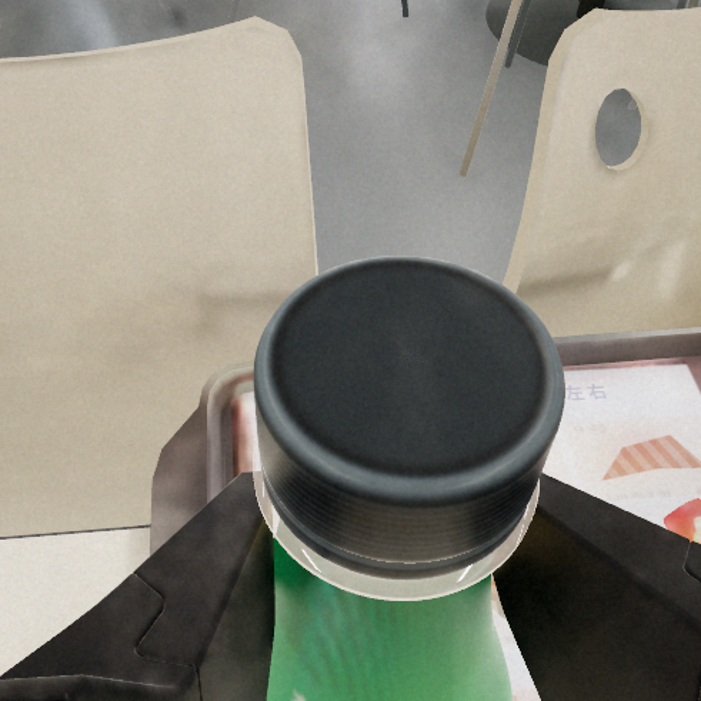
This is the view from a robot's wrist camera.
* **the surface at column 16, row 530 depth from viewpoint (centimetres):** 73.1
* **estimated depth of the surface at column 576, row 413 (centimetres):** 44.6
* **the surface at column 32, row 381 depth from viewpoint (centimetres):** 66.5
* **camera-nearest of the surface at column 206, row 84 and the surface at column 608, row 508:** surface at column 608, row 508
